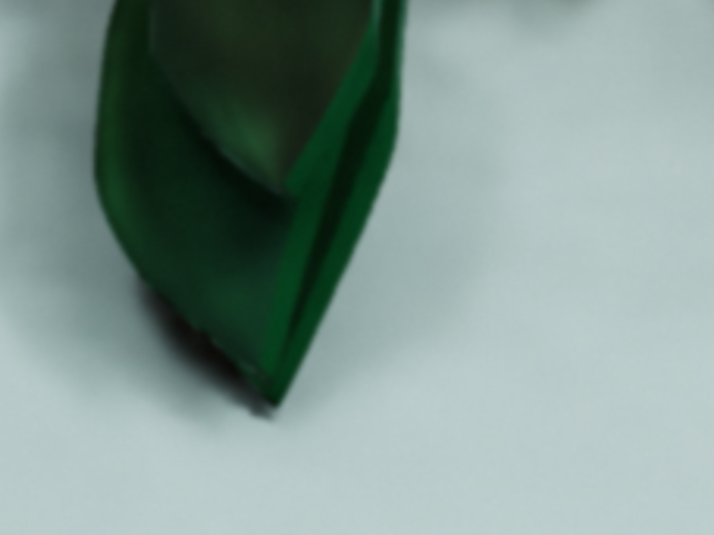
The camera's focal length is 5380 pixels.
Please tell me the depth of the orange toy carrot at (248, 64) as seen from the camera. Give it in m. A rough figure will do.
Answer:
0.45 metres.
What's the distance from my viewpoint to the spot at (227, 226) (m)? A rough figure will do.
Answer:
0.46 metres.
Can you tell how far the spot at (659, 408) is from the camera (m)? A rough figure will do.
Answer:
0.47 metres.
